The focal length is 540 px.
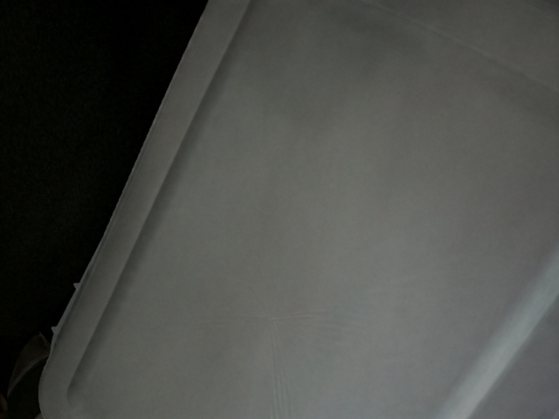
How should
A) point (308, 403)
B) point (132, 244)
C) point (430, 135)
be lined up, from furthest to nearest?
point (132, 244), point (308, 403), point (430, 135)

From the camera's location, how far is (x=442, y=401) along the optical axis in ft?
1.07

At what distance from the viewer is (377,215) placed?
36.7 cm

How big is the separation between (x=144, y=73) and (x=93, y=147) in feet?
0.32

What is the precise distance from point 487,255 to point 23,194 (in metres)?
0.48

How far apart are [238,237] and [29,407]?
411 mm

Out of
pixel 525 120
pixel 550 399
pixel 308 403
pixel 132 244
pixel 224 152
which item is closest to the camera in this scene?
pixel 550 399

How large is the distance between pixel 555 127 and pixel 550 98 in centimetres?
1.6

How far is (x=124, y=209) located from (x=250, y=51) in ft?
0.65

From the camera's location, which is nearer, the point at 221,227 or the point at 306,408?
the point at 306,408

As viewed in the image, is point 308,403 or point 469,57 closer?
point 469,57

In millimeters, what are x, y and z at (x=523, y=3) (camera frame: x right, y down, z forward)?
(136, -114, 303)

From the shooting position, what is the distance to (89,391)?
1.794ft

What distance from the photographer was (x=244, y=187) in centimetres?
44.3

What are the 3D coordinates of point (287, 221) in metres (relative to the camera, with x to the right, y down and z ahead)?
(0.006, 0.009, 0.417)

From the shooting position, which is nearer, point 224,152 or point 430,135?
point 430,135

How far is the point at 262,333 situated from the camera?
42.7 centimetres

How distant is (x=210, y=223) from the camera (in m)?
0.46

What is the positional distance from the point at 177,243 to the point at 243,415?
6.14 inches

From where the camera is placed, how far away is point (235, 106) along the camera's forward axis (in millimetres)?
449

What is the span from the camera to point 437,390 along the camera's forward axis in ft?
1.08

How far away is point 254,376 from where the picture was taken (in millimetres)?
429

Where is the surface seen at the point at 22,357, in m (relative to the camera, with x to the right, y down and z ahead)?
(-0.353, 0.203, 0.747)
